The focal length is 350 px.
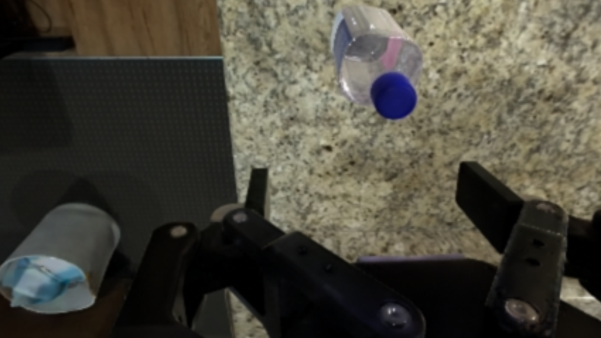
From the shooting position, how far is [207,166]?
1570 mm

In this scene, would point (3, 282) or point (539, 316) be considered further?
point (3, 282)

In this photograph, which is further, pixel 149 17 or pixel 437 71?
pixel 149 17

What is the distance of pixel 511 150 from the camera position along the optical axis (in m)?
0.483

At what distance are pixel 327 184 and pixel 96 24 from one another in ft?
3.787

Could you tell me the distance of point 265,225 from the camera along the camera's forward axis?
0.363ft

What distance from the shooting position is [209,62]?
4.173 feet

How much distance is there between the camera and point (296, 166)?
50.0cm

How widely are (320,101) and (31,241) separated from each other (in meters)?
1.602

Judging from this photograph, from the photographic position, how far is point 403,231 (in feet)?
1.897

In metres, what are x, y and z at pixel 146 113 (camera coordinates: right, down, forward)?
(-0.638, -0.239, 1.406)

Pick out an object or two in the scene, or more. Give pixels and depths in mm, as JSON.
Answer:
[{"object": "crumpled packet", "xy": [24, 290], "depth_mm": 1575}, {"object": "water bottle", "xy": [383, 50], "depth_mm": 259}, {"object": "waste bin", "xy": [86, 239], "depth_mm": 1547}]

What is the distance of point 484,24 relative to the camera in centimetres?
37.9

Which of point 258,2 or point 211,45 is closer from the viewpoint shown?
point 258,2

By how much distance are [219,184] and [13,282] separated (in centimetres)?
94.8

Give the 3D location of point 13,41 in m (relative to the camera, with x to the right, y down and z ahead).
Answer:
(-1.015, -0.455, 1.156)

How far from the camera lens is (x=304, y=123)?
1.501 ft

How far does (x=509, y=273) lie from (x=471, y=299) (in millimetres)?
11
